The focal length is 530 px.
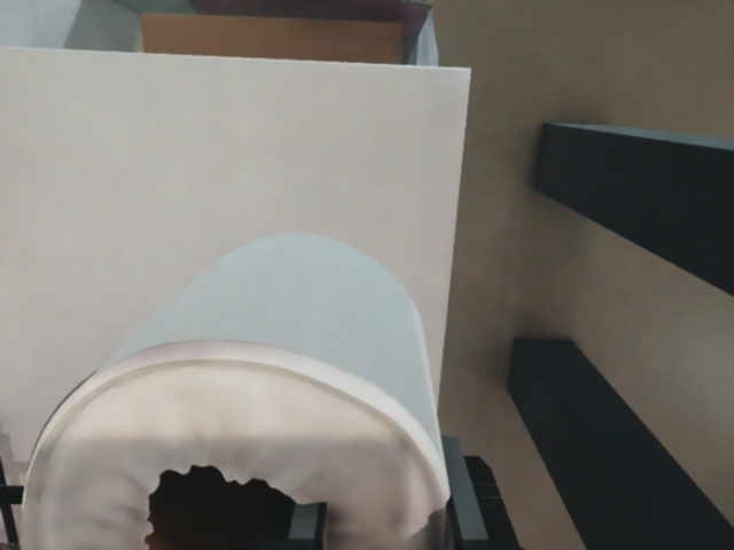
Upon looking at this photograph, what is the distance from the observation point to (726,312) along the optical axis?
4.123 feet

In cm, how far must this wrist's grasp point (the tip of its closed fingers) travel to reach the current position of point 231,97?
31.6

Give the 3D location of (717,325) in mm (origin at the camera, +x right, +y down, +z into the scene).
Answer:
(839, 122, 1268)

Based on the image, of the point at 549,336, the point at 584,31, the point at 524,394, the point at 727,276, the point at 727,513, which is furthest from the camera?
the point at 727,513

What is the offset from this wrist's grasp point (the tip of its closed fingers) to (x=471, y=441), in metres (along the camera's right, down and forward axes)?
(0.267, 0.378, 1.233)

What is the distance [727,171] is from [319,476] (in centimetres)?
60.3

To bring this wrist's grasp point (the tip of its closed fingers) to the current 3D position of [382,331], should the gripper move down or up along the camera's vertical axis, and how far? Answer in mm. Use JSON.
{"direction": "up", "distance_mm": 37}

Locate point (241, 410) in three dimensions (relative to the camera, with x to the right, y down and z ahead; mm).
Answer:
(-25, 27, 104)

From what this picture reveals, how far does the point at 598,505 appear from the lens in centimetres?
81.8

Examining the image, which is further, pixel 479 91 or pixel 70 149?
pixel 479 91

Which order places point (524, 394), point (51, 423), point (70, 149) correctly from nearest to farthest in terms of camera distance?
1. point (51, 423)
2. point (70, 149)
3. point (524, 394)

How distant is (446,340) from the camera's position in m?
1.27

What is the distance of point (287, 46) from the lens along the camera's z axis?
560mm

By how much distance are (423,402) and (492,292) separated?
1146 mm

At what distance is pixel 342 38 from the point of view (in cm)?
55.9

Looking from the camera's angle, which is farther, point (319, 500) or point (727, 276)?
point (727, 276)

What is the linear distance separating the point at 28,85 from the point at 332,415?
0.39 meters

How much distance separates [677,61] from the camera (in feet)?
3.54

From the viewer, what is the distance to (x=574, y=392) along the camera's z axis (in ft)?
3.43

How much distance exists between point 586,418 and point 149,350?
993 mm

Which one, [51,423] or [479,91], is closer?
[51,423]

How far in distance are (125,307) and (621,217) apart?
0.67 m

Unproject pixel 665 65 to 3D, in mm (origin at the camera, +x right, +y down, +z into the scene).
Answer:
(610, -427, 1080)

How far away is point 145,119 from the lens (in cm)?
37.9

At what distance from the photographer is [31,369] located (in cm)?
44.1

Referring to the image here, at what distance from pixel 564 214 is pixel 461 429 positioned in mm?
591

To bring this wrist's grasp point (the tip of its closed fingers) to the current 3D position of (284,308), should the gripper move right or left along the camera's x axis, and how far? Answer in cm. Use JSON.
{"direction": "left", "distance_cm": 2.3}
